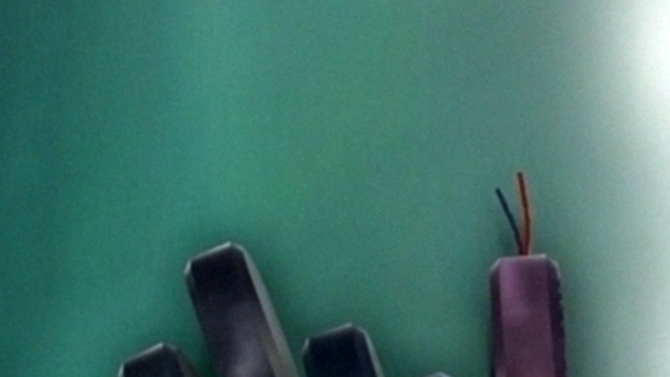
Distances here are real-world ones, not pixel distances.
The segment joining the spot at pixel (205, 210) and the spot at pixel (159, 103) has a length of 12 millimetres.
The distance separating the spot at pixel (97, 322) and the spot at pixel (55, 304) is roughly 5 millimetres.
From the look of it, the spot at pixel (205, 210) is 132 millimetres from the camera.
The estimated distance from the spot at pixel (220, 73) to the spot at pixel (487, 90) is 25 millimetres.
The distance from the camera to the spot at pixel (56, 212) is 134 millimetres.
